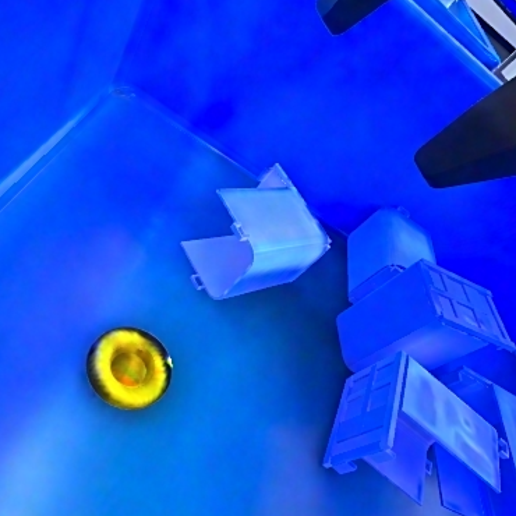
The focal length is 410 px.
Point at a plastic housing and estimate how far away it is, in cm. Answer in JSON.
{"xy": [410, 292], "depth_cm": 13.4}
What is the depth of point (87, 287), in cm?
11.5
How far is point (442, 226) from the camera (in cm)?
18.4
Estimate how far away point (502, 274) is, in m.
0.19
